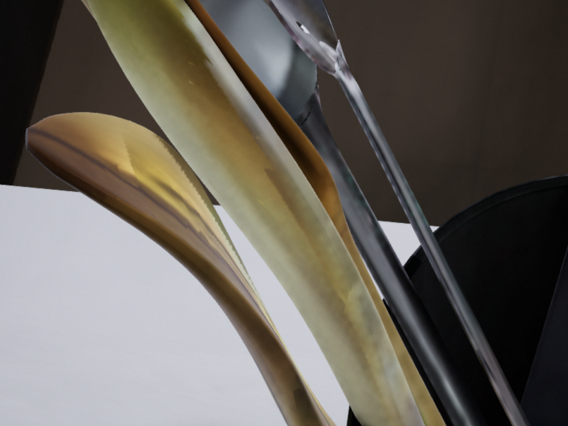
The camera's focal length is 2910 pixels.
Q1. What's the camera depth reading for the steel skimmer @ (317, 40)? No need to be exact.
A1. 0.67 m.

Q2. What depth would a depth sensor at the camera report for the spot at (366, 275)? No need to be exact.
A2. 0.64 m.

Q3. Find the distance between the wooden turner @ (147, 24) and the camera. No need to be exact.
A3. 0.58 m.

